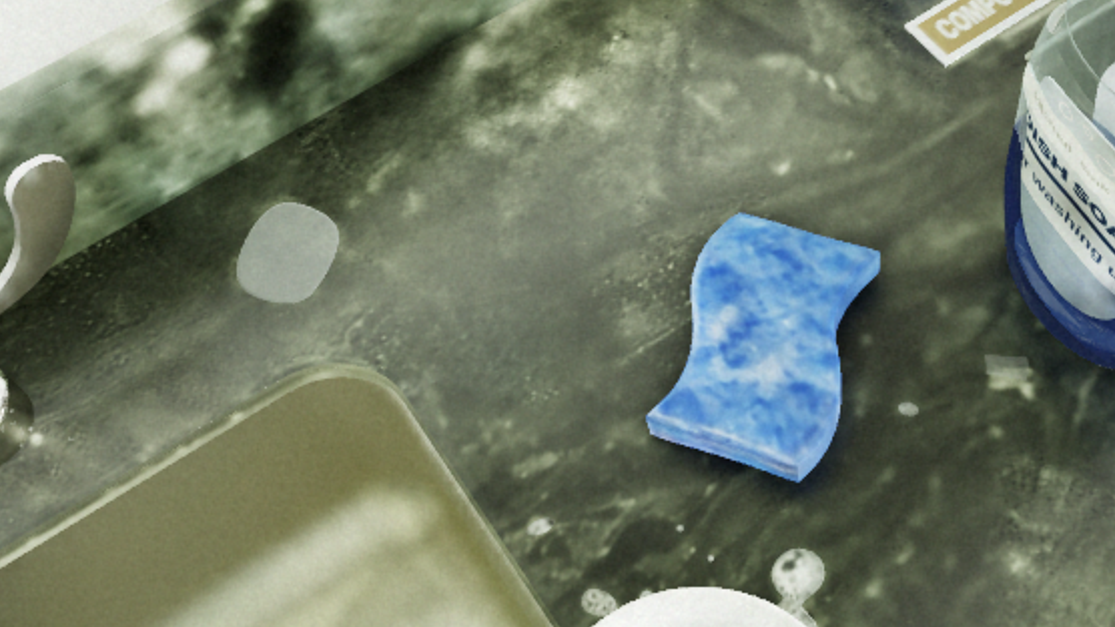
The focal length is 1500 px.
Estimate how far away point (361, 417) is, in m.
0.736
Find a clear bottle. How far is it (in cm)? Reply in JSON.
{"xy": [1103, 223], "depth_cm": 57.6}
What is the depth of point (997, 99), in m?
0.730
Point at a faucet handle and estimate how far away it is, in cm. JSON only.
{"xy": [47, 225], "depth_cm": 64.1}
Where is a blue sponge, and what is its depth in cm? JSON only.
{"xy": [740, 285], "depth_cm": 66.6}
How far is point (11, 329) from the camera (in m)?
0.710
